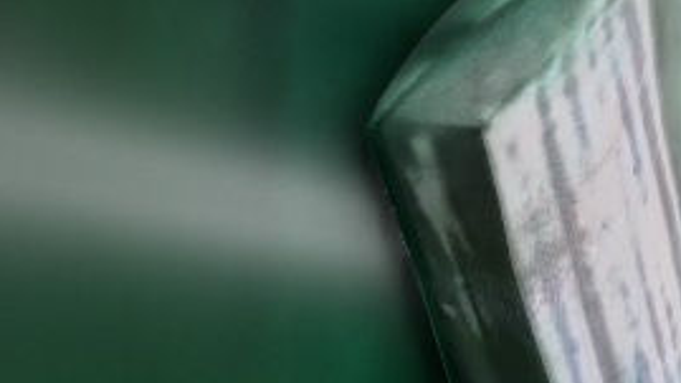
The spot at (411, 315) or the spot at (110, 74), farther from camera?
spot at (411, 315)
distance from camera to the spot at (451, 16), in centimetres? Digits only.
38.3
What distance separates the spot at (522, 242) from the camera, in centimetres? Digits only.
36.3
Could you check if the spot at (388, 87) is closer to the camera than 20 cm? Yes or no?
no
